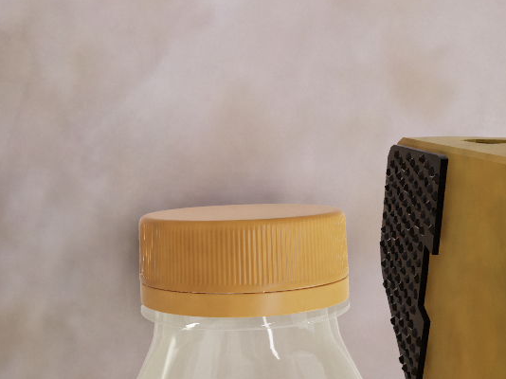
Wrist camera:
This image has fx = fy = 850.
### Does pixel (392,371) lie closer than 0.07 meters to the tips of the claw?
no

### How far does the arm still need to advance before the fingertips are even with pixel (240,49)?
The forward distance from the fingertips along the tool axis to pixel (240,49) is 10.7 centimeters.

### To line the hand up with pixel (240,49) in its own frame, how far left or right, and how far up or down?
The sideways and vertical offset from the gripper's axis to pixel (240,49) is 0.9 centimeters to the right and 2.4 centimeters down.

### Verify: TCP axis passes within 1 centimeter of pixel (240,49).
no

